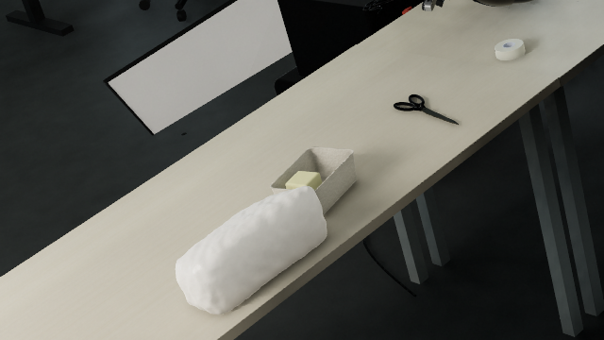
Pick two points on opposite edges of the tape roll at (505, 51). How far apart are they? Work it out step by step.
Real size: about 7.5 cm
Edges: (494, 49), (524, 49)
Apparent size = 524 - 494 = 30 px
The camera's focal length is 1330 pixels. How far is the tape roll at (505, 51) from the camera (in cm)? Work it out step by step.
Depth = focal length * real size / apparent size = 1330 * 7.5 / 30 = 332.5 cm
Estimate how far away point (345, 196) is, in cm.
295.5
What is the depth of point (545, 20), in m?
3.499
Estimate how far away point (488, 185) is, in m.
4.333
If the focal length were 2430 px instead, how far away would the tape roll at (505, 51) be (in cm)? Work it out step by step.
Depth = focal length * real size / apparent size = 2430 * 7.5 / 30 = 607.5 cm
